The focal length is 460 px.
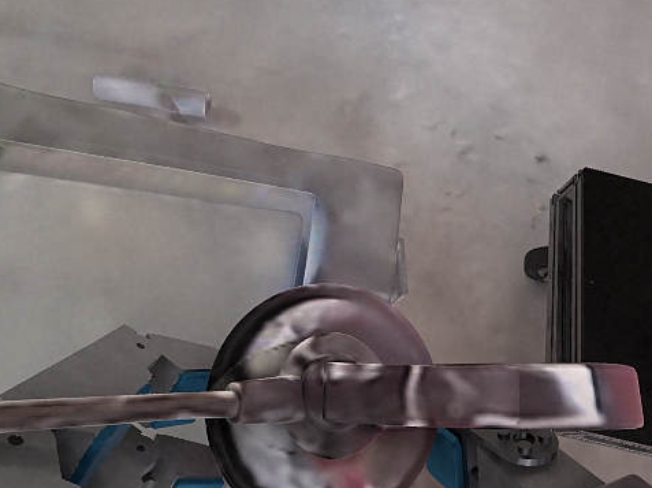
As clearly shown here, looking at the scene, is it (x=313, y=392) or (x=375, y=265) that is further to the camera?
(x=375, y=265)

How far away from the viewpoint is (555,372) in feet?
0.373

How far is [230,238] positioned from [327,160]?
0.130 meters

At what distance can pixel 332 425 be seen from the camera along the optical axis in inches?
4.63

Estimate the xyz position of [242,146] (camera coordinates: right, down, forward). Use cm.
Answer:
(-6.7, -7.9, 37.8)

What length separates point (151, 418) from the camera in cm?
10.3

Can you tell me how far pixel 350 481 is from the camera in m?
0.140

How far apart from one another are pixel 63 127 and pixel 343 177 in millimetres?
218

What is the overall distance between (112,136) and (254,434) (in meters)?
0.303

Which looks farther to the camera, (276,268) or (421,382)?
(276,268)

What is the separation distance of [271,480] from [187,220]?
0.182 meters

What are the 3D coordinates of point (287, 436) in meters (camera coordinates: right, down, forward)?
(-0.011, 0.058, 0.141)

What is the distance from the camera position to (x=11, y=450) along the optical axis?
94 millimetres

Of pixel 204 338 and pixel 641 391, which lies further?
pixel 641 391

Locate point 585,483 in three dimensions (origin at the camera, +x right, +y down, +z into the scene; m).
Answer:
(0.068, 0.063, 0.117)

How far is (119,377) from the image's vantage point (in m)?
0.133

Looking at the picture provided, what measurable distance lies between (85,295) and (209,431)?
152mm

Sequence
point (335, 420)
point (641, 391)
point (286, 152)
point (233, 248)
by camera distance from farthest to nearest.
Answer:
point (641, 391)
point (286, 152)
point (233, 248)
point (335, 420)

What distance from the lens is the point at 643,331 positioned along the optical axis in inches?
30.89

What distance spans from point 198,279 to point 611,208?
0.888m

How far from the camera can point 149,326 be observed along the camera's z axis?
260mm

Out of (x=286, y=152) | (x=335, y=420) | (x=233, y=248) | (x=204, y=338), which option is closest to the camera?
(x=335, y=420)

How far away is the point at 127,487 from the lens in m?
0.143
